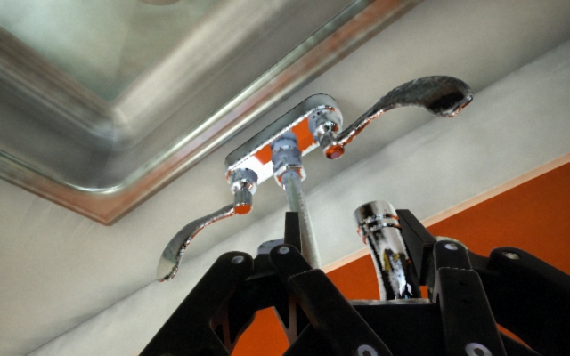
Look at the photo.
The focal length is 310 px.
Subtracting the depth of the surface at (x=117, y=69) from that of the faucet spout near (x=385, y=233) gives -0.226 m.
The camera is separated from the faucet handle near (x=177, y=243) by 0.305 m.
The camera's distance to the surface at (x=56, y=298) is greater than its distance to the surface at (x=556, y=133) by 0.239 m.
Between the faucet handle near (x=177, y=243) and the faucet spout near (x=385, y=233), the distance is 0.230 m.
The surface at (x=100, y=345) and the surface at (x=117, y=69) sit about 0.421 m from each other.
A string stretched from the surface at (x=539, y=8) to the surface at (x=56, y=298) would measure 0.708 m.
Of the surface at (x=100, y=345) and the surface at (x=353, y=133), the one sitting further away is the surface at (x=100, y=345).
